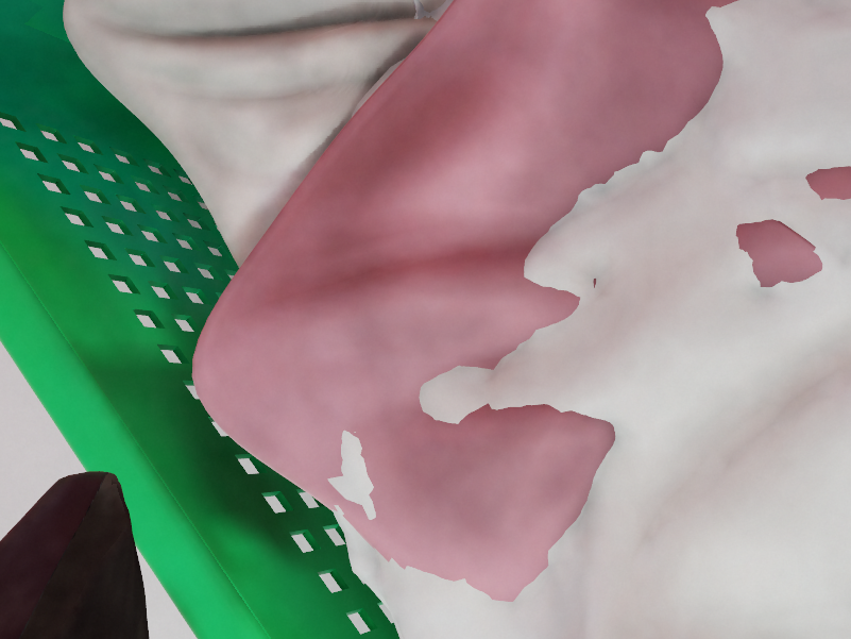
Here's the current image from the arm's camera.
Query: find the forward offset of point x=611, y=433 from the fingertips along the tool axis
I need it in mm. Answer in JSON.
Result: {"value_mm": 106}
Query: In which lateral direction, left or right, does point x=611, y=433 sit relative to the gripper? Answer in JSON.
Result: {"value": "right"}
Query: How far does point x=126, y=148 sit from the gripper fingertips? I need it in mm. Answer in JSON.
Result: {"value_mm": 316}
